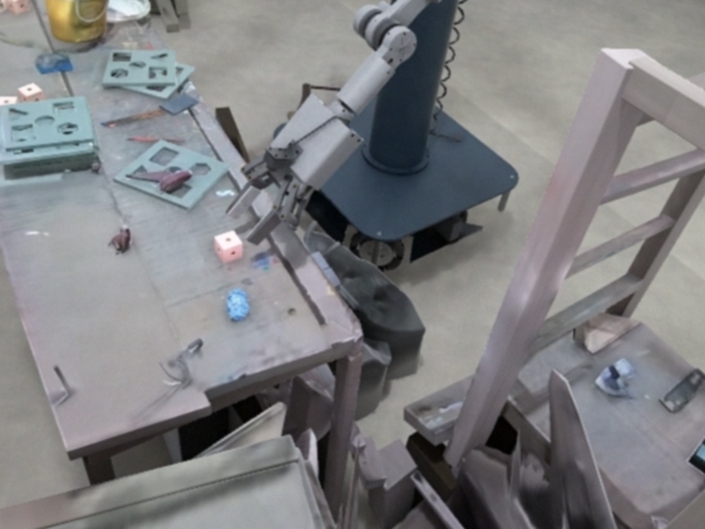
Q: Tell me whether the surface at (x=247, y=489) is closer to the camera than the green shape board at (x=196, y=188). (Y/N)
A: Y
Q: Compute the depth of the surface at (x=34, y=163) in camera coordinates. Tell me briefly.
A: 1053 millimeters or so.
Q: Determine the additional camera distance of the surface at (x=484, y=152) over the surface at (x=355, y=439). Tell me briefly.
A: About 760 millimeters further away.
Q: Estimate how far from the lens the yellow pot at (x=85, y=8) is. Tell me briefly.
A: Close to 1287 millimeters.
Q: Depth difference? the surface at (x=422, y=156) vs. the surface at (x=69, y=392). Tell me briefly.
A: The surface at (x=422, y=156) is 1020 millimeters farther back.
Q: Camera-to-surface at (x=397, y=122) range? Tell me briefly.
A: I'd estimate 1712 millimeters.
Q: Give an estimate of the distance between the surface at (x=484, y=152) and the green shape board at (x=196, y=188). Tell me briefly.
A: Looks like 1079 millimeters.
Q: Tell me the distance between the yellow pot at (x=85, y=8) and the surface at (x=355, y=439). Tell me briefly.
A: Looks like 942 millimeters.
